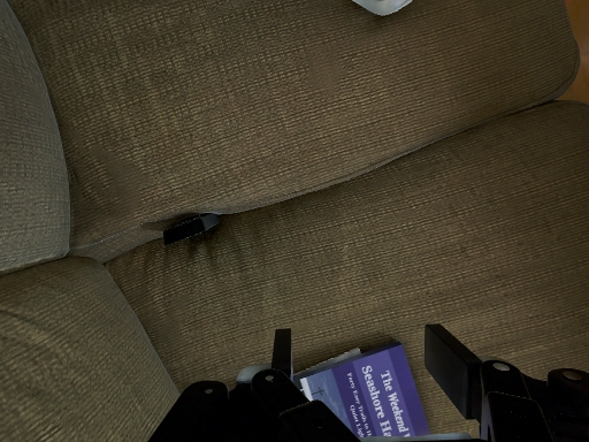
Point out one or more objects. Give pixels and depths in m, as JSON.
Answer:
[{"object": "dark grey remote", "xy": [192, 225], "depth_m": 0.339}]

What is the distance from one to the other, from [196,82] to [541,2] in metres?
0.395

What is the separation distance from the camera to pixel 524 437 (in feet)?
0.245

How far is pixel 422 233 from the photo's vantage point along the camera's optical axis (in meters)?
0.376

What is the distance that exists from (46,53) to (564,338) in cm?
63.4

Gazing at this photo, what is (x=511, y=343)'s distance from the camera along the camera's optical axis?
0.368 metres

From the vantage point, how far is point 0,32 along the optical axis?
0.935ft

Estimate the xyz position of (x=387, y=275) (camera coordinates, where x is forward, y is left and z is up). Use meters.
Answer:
(0.373, -0.105, -0.062)

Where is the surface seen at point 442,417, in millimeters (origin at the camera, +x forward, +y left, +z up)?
(374, -168, -222)

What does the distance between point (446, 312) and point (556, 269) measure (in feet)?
0.429

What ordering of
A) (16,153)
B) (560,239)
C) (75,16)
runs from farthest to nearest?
(560,239) → (75,16) → (16,153)

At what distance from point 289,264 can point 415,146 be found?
7.79 inches

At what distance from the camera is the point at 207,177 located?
34.3cm

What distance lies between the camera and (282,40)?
1.126ft

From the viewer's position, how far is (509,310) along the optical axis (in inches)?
14.39

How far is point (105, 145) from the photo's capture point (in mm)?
337

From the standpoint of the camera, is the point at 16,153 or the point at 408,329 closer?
the point at 16,153

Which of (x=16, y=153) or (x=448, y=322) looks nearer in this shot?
(x=16, y=153)
